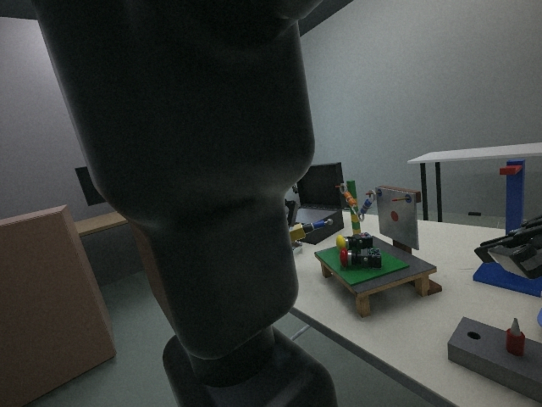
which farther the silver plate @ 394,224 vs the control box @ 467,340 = silver plate
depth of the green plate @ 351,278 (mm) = 484
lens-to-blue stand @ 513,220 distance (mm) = 483
